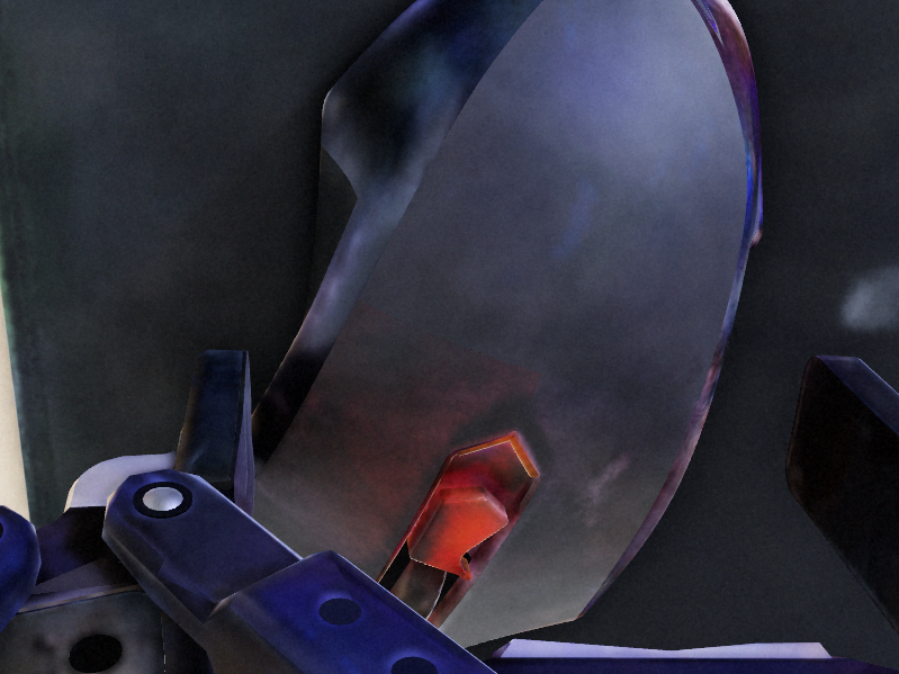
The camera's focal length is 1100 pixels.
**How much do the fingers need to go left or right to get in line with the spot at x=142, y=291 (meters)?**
0.058 left

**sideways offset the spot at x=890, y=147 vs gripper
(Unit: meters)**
0.059 right

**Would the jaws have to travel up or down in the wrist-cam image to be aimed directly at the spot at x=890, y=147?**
up

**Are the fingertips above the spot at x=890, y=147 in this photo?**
no

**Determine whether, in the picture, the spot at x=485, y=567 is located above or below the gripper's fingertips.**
below

